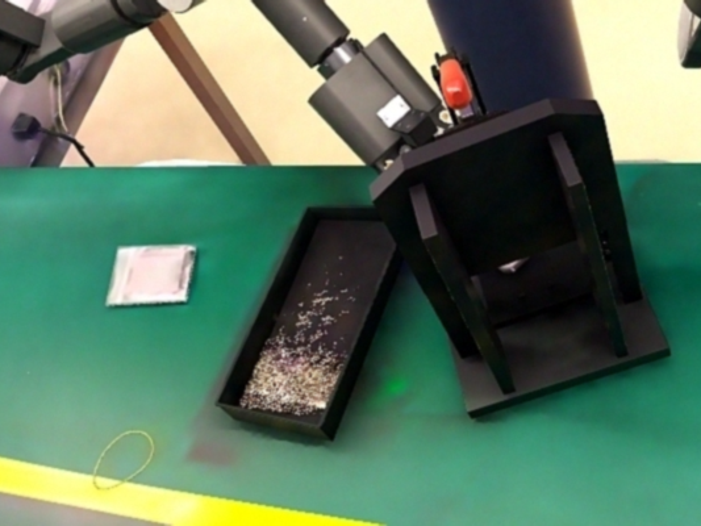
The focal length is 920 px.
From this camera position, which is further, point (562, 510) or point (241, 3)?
point (241, 3)

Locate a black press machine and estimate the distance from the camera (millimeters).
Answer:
(535, 167), 631 millimeters

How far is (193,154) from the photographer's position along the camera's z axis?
2324 millimetres

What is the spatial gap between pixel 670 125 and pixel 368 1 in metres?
0.914

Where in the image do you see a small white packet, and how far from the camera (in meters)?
(142, 282), 1.024 meters

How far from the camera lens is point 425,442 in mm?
800

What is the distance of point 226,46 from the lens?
2.528m

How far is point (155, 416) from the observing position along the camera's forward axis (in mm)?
922

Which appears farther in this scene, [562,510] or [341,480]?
[341,480]

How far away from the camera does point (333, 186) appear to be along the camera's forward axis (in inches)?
39.83

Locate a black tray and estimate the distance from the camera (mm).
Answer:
(355, 224), 965 mm

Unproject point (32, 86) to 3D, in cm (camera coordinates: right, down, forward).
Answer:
(-52.1, -29.0, 150.9)

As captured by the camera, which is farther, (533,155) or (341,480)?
(341,480)

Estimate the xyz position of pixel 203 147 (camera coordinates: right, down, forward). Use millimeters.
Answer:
(-371, -290, 2325)

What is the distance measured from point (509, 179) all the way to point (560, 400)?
0.764 feet

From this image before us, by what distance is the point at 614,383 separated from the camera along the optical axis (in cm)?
76.8

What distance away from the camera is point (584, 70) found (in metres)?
1.286

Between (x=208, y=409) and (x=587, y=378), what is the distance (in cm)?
36.5

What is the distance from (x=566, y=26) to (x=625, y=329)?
0.562 m

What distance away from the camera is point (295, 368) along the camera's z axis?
2.911 ft
